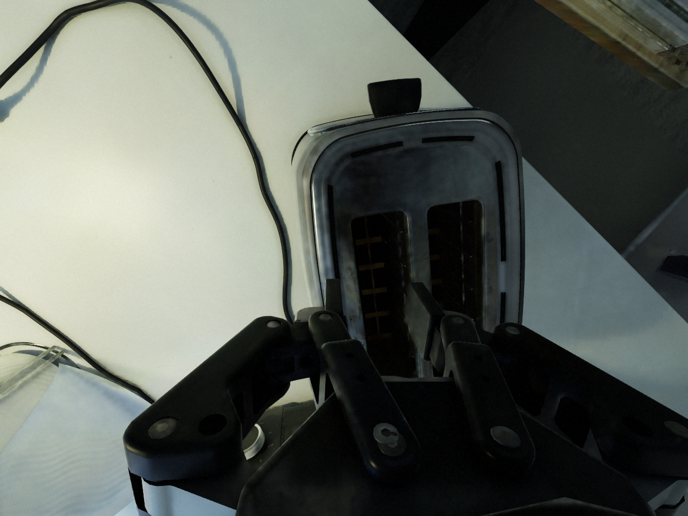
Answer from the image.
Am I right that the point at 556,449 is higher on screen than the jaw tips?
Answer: no
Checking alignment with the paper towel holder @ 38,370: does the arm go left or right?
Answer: left
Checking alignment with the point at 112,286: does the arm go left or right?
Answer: left
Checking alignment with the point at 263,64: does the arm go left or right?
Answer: left
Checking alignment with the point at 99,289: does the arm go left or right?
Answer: left
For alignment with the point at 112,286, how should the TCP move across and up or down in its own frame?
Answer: 27.8 cm left / 8.7 cm down
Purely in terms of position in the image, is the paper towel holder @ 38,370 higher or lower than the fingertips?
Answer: lower
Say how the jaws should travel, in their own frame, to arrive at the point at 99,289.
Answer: 29.3 cm left / 9.2 cm down / 22.7 cm forward
